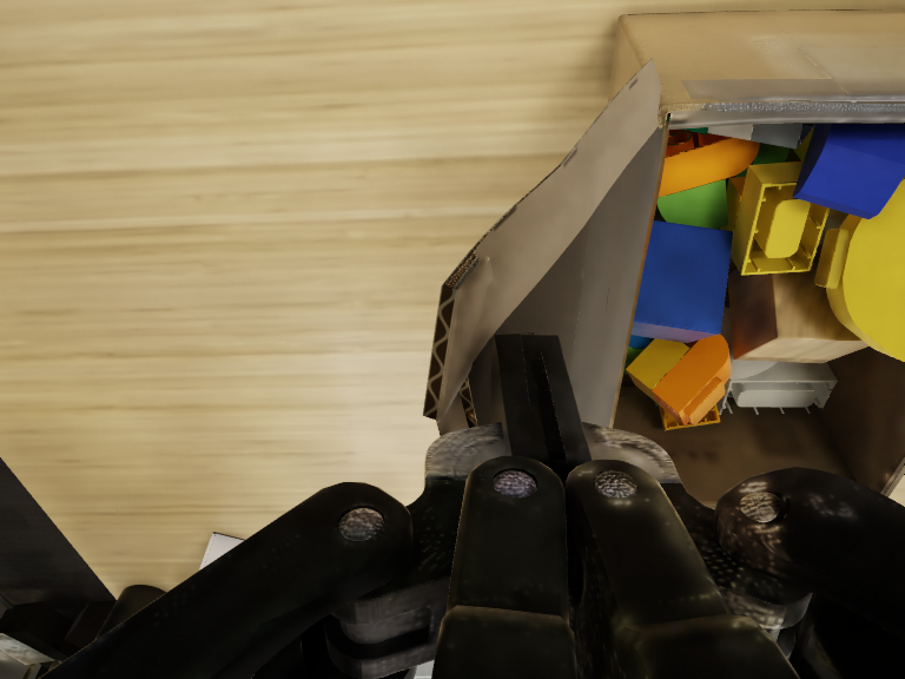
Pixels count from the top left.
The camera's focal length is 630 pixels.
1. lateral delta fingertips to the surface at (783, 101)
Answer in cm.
Right by 9.5 cm
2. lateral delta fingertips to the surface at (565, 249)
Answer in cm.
Right by 1.3 cm
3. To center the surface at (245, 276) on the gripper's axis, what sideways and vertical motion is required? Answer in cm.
Left by 14.2 cm and down by 9.3 cm
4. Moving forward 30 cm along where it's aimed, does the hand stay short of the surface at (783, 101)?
Nope
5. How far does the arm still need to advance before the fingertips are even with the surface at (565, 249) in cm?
4.0 cm
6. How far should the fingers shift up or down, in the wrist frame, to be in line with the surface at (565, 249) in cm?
Up by 1.0 cm
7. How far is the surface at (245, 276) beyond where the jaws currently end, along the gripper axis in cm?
25.5 cm
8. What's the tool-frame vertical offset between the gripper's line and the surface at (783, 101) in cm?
Up by 3.1 cm
